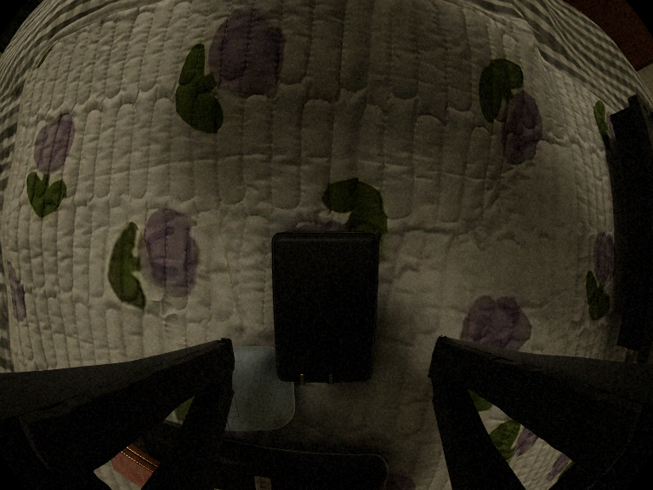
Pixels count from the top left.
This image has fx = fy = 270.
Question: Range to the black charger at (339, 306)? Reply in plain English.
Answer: The black charger at (339, 306) sits about 0.105 m away.

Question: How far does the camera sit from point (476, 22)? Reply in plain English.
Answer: Looks like 0.096 m.

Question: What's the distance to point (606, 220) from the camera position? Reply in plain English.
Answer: 0.121 m, roughly.

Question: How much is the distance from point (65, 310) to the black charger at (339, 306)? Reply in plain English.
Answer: roughly 0.189 m

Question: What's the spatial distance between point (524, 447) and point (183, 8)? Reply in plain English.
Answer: About 0.361 m apart.

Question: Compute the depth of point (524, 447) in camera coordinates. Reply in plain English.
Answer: The camera is 0.112 m from point (524, 447).

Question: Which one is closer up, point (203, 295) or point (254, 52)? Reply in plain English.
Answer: Point (254, 52) sits closer.

